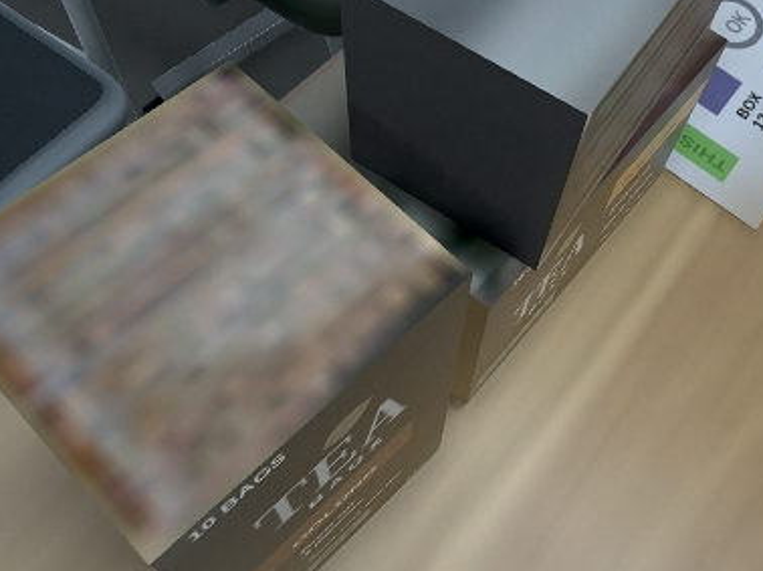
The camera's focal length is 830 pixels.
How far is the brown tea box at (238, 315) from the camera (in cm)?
17.9
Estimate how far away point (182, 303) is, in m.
0.185
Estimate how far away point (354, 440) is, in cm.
21.5
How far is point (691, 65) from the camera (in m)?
0.309
